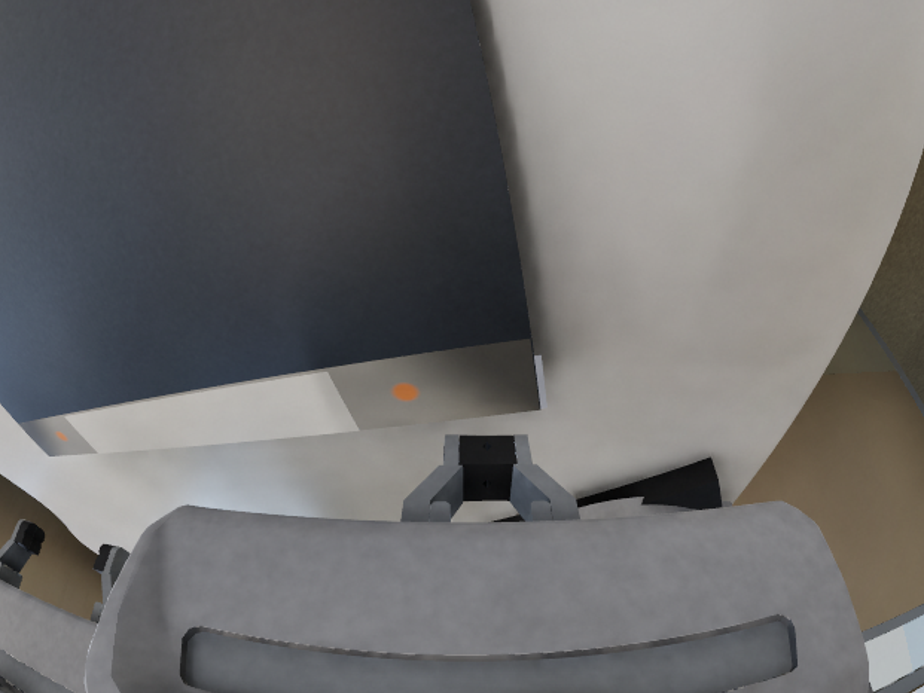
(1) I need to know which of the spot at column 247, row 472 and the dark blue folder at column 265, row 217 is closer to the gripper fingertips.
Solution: dark blue folder
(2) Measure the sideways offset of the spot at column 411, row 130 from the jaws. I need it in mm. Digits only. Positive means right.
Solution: -22
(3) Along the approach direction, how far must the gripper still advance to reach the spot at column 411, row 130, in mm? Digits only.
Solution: 6
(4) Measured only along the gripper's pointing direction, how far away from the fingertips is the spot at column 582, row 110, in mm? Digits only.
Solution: 18
